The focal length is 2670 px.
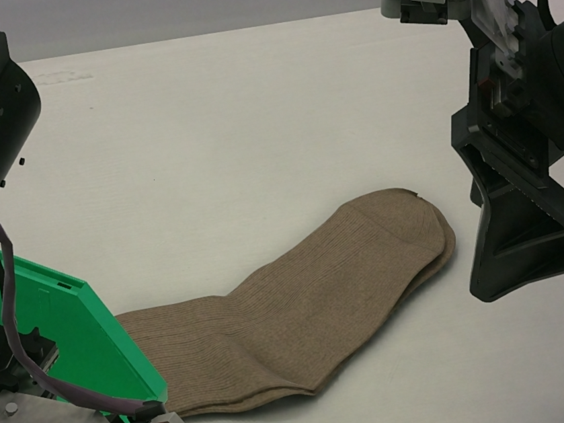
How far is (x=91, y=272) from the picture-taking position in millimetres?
1565

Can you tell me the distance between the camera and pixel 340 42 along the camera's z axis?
171.9 centimetres

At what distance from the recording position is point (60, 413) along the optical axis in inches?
43.73

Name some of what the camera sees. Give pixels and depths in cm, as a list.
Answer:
- brown socks [351,261]: 154.7 cm

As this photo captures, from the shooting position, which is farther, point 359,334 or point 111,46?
point 111,46

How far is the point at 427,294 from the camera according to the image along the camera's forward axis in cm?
154.4

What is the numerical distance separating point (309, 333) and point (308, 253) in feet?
0.219

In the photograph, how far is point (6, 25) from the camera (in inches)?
68.04

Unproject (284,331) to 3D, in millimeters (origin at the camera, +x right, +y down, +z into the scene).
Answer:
(2, 67, 1501)

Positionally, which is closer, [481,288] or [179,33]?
[481,288]

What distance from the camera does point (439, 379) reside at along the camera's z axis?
58.79 inches

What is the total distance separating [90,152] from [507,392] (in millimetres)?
322

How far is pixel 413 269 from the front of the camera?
153.5cm

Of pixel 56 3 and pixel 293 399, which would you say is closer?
pixel 293 399

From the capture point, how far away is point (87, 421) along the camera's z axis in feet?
3.611

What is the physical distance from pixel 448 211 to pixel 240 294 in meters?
0.149

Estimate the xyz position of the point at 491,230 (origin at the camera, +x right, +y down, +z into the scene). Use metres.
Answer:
(0.099, 0.009, 1.269)

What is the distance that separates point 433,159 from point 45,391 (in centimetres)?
53.2
